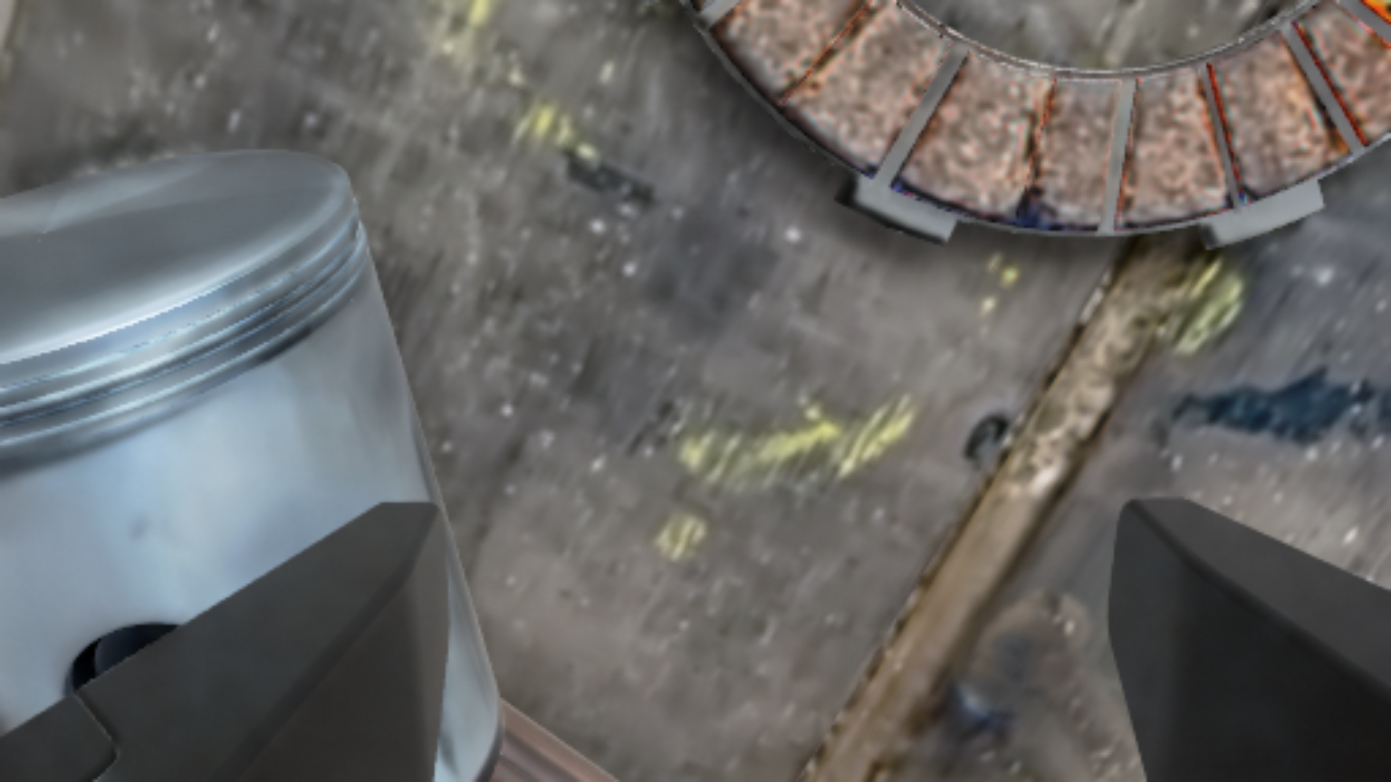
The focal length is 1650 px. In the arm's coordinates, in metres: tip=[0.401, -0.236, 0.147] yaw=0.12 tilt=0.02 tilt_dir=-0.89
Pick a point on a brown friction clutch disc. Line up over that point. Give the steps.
Brown friction clutch disc: pixel (1066, 145)
Where the gripper would land: (716, 193)
Offset right in the picture: about 0.038 m
Offset up in the picture: about 0.007 m
Picture right, in the arm's axes = (cos(yaw), sin(yaw)) = (cos(0.12), sin(0.12)) = (0.993, 0.120)
Picture up, in the arm's axes = (-sin(yaw), cos(yaw)) = (-0.120, 0.993)
Move = offset right * picture right + offset up * picture up = 0.038 * (0.993, 0.120) + 0.007 * (-0.120, 0.993) = (0.037, 0.012) m
New position = tip + move = (0.401, -0.236) + (0.037, 0.012) = (0.438, -0.224) m
Length of the move = sqrt(0.037^2 + 0.012^2) = 0.039 m
Lined up already (within 0.02 m)? 0.039 >= 0.02, so no
